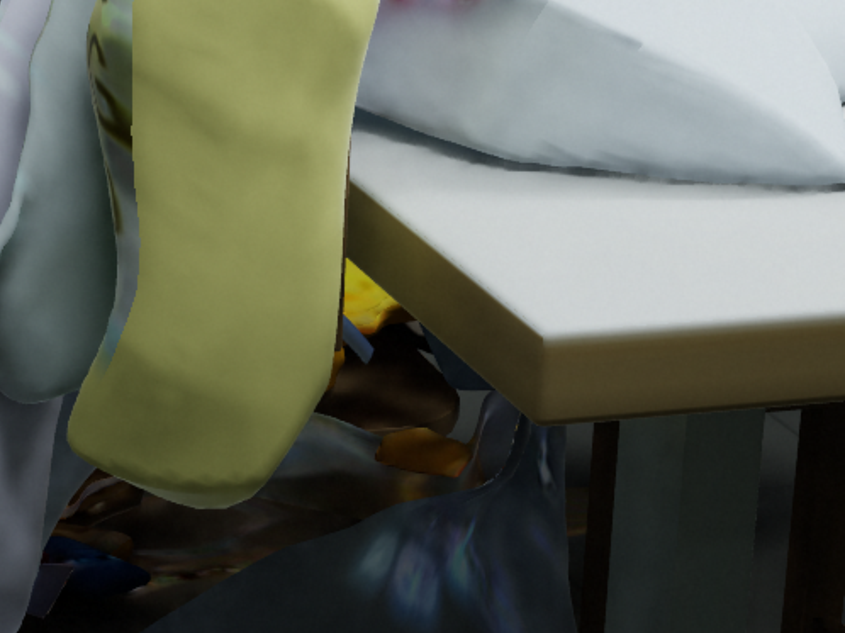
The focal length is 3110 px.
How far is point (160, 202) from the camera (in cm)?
133.2
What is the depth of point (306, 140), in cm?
132.6
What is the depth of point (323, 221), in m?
1.34
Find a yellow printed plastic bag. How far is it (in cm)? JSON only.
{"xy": [235, 128], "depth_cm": 131.8}
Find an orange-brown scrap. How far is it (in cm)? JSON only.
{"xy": [448, 457], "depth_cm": 199.3}
